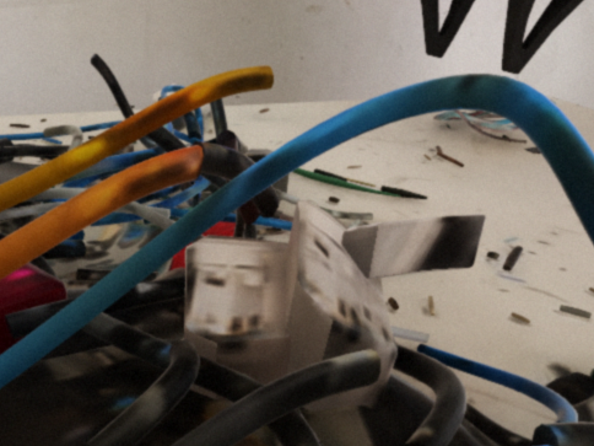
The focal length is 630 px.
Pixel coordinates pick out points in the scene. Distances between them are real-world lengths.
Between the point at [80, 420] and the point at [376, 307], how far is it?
~2.7in
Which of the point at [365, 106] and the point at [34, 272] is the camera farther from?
It's the point at [34, 272].
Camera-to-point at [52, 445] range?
That's 4.7in.
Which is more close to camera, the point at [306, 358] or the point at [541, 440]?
The nearer one is the point at [541, 440].
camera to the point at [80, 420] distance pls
Looks like 5.0in.
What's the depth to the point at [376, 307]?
I'd say 5.7in.
